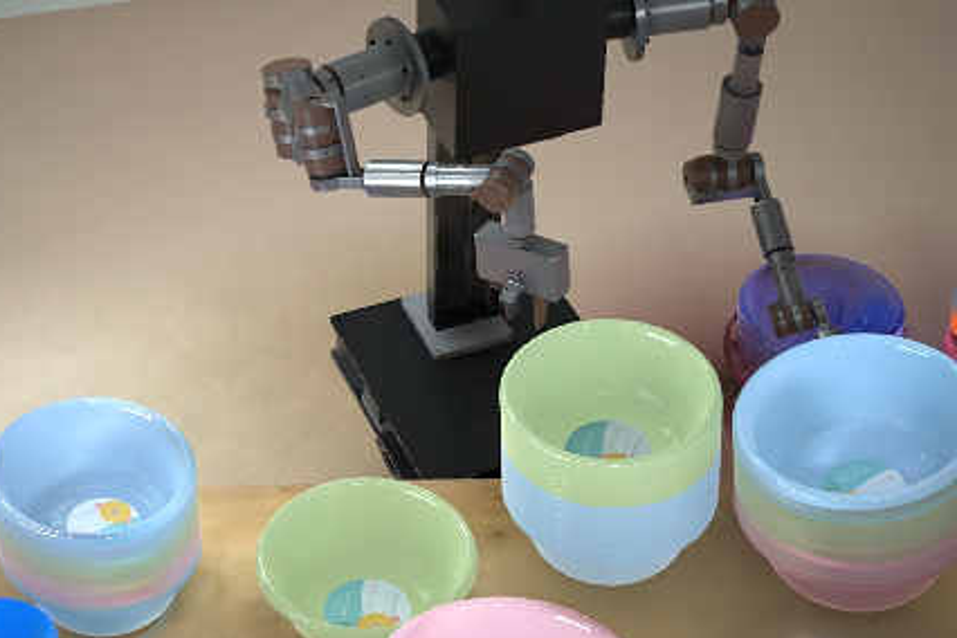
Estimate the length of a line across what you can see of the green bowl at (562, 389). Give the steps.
Actual span ≈ 34.6 cm
Edge pixels: (498, 396), (721, 396)
Span in pixels = 721 - 498 = 223 px
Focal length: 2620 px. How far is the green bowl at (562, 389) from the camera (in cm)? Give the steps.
Depth = focal length * actual span / span in pixels = 2620 * 34.6 / 223 = 406.5 cm
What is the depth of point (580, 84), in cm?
457.4
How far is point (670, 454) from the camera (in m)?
3.989
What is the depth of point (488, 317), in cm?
520.8
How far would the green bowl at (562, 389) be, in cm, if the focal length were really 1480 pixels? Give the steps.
Depth = focal length * actual span / span in pixels = 1480 * 34.6 / 223 = 229.6 cm
